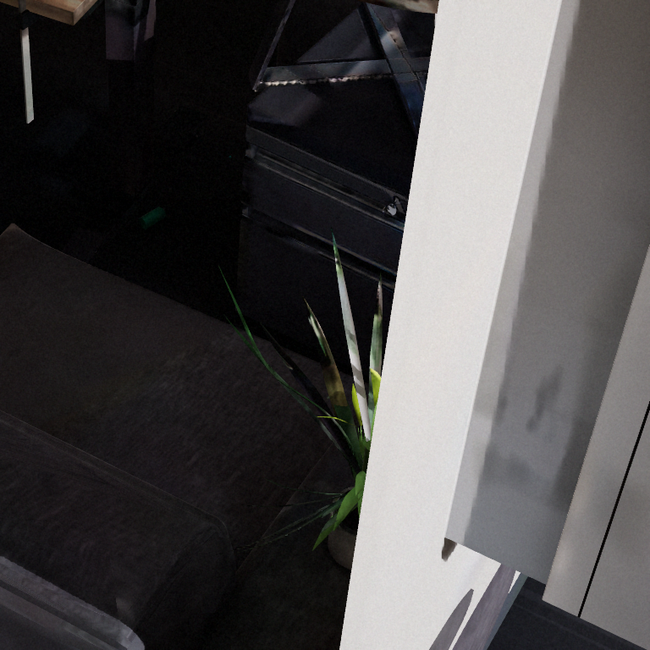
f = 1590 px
The camera depth at the spot at pixel column 60, row 529 is 214cm.
From the lens, the potted plant at column 342, row 428 is about 231cm away.
In the comparison between the spot at pixel column 322, row 644 and the spot at pixel column 329, row 338, the closer to the camera is the spot at pixel column 322, row 644.
The camera is separated from the spot at pixel column 404, row 417 by 159cm.
The spot at pixel column 188, row 344 sits 290cm from the camera.
From where the picture was taken, the spot at pixel column 414, row 69 is about 315cm away.
As far as I can tell, the spot at pixel column 381, row 189 is 299cm from the camera.
